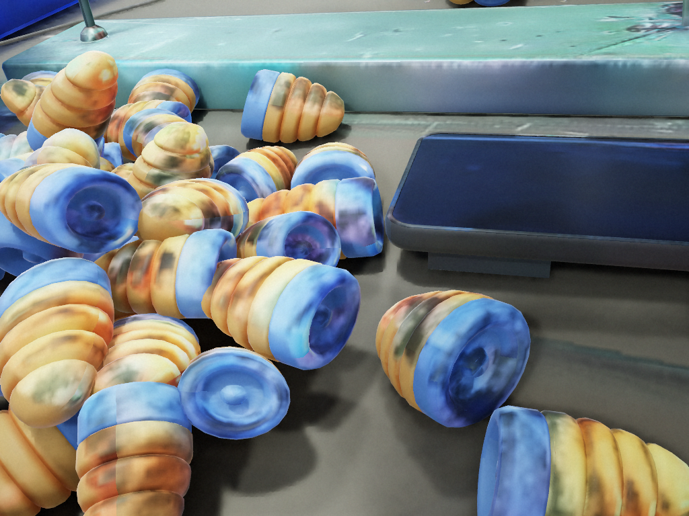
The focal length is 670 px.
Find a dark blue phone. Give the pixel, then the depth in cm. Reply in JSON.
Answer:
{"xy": [547, 197], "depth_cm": 18.7}

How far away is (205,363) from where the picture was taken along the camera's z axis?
13.1cm

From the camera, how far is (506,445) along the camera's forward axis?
0.386ft

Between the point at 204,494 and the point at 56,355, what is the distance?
0.139 ft

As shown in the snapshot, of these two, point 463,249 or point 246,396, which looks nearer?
point 246,396

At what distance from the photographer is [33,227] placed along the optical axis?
0.482 ft

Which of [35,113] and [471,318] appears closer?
[471,318]

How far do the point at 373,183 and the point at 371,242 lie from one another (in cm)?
2.0

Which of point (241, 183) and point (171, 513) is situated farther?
point (241, 183)

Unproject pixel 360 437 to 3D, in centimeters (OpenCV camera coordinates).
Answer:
(0.4, 4.0, 14.8)

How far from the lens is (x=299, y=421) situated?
154 millimetres

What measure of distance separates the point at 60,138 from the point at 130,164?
3.3cm

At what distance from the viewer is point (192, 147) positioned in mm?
189

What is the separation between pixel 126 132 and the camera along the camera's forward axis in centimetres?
22.1

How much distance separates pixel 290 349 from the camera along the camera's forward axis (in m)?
0.138

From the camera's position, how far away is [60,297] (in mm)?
134

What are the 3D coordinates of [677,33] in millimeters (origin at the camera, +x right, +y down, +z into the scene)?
(126, -85, 255)

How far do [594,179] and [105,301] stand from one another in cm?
13.7
